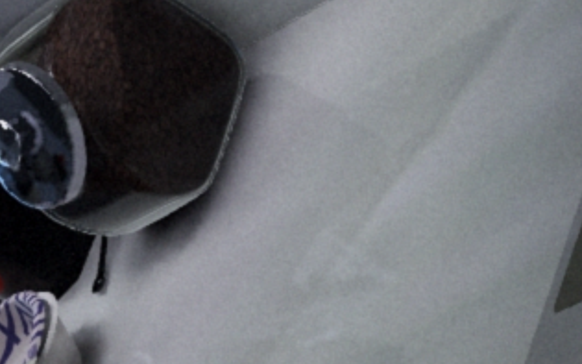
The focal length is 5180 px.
The glass coffee bean jar located at (x=150, y=93) is at a depth of 4.45m.
The surface at (x=71, y=283) lies at roughly 4.64m from the camera.
From the viewpoint of this photo, the surface at (x=74, y=230) is 4.64m away.
Measured in 3D, the distance from the surface at (x=71, y=283) to the glass coffee bean jar located at (x=150, y=93) is 0.26m.
The surface at (x=56, y=182) sits 4.44m from the camera.
The surface at (x=30, y=130) appears at a camera distance of 4.44m.
